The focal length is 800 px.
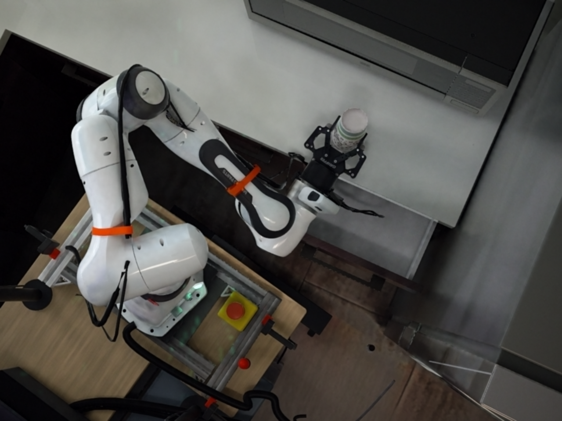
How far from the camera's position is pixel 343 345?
2.704m

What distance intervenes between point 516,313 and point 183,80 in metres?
1.176

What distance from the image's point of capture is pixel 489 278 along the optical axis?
1235mm

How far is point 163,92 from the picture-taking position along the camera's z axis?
61.10 inches

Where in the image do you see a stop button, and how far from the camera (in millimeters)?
(241, 318), 1800 millimeters

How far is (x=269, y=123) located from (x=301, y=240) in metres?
0.300

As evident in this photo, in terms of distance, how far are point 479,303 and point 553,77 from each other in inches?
19.39

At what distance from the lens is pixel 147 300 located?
5.774 feet

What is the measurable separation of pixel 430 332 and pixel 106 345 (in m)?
0.773

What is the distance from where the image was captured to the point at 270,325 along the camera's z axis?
178.2 centimetres

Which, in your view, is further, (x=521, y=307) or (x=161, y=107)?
(x=161, y=107)

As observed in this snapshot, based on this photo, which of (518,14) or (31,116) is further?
(31,116)

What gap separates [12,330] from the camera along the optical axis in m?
1.915

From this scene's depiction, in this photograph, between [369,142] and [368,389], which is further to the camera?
[368,389]

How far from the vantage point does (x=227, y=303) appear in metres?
1.814

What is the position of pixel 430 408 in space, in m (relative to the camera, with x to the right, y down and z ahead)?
(0.498, 0.663, 2.668)

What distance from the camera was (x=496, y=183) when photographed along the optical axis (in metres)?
1.588

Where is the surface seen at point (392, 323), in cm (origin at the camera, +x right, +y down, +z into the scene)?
(34.2, 34.7, 244.2)
